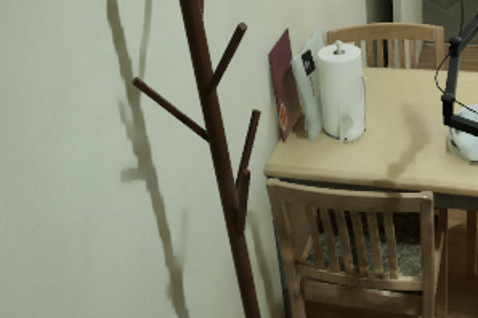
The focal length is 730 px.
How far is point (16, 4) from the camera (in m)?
1.14
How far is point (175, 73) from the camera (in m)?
1.70
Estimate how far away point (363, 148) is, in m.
2.38
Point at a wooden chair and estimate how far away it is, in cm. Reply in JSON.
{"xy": [377, 246], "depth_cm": 209.7}
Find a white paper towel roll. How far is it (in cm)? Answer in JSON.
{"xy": [340, 93], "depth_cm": 236.4}
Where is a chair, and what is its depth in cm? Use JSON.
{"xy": [395, 32], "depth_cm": 299.1}
